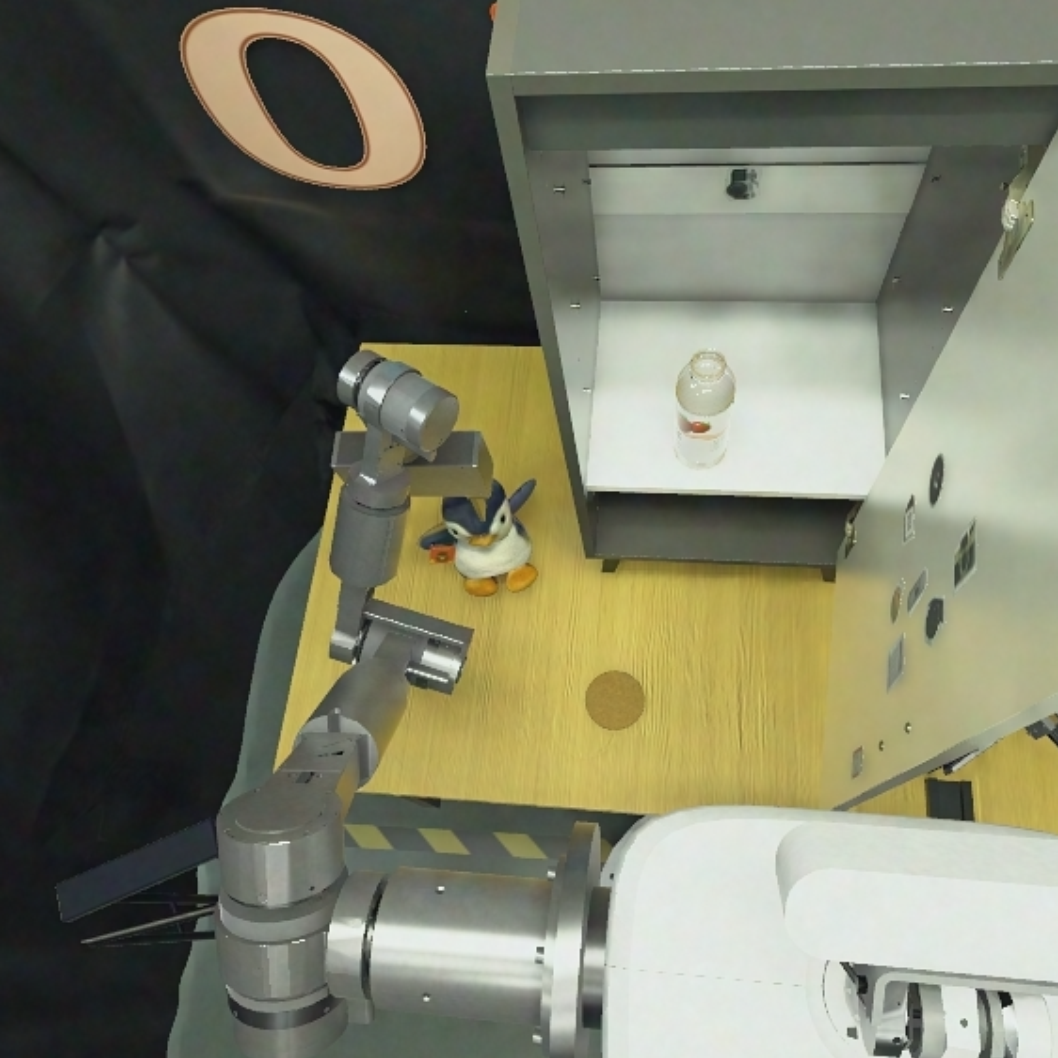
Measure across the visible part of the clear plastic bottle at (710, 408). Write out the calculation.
Actual size ~ 6.2 cm
Opposite edges: (675, 407), (731, 410)
Size in pixels = sqrt((731 - 675)**2 + (410 - 407)**2) = 56 px
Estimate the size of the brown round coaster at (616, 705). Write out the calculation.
Actual size ~ 9.0 cm
Opposite edges: (614, 670), (614, 729)
Size in pixels = 729 - 670 = 59 px
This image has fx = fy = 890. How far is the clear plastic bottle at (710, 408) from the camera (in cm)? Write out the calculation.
Depth = focal length * actual size / size in pixels = 890 * 6.2 / 56 = 98.5 cm
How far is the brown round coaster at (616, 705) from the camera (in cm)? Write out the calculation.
Depth = focal length * actual size / size in pixels = 890 * 9.0 / 59 = 135.8 cm
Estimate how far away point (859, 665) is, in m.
0.991
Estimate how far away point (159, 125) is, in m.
1.283
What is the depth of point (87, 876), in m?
1.373
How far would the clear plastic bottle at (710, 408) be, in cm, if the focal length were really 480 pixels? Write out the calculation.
Depth = focal length * actual size / size in pixels = 480 * 6.2 / 56 = 53.1 cm
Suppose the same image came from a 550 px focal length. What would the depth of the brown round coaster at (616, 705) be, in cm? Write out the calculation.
Depth = focal length * actual size / size in pixels = 550 * 9.0 / 59 = 83.9 cm
